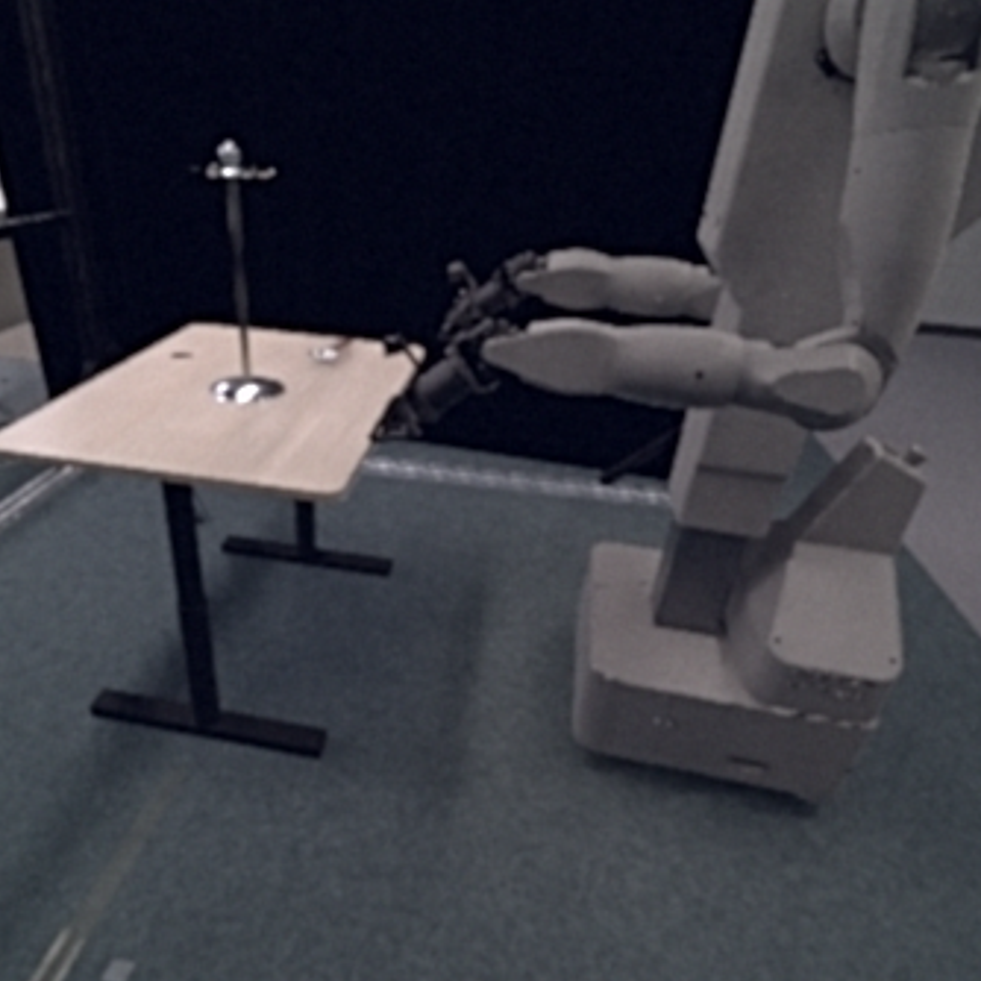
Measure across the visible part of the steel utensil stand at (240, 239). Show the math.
Physical span ≈ 42.9 cm
Opposite edges: (237, 150), (247, 401)
Apparent span = √((247 - 237)² + (401 - 150)²) = 251 px
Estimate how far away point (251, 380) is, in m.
1.380
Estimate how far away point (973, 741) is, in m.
1.524
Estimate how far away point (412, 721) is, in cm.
149.1
